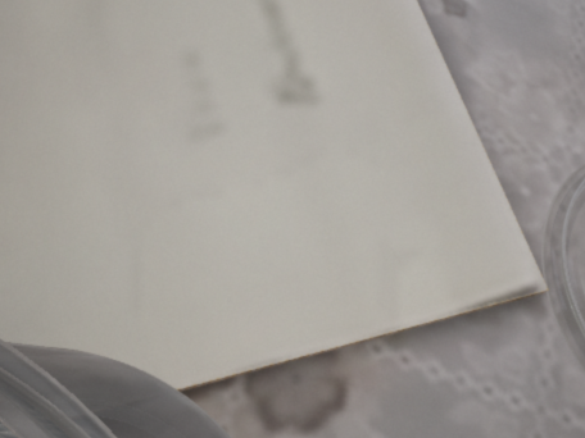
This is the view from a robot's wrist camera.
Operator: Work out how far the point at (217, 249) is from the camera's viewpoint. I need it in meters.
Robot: The camera is 0.259 meters from the point at (217, 249).
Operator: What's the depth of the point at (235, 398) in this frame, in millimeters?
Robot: It's roughly 243 millimeters from the lens.
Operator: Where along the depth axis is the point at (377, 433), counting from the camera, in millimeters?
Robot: The depth is 250 millimeters.
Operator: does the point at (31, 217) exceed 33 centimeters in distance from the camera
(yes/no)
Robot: no
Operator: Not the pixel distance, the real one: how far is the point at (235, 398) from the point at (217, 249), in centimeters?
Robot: Around 5.5 centimeters, point to point.
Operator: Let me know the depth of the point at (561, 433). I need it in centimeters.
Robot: The point at (561, 433) sits about 26.7 centimeters away.
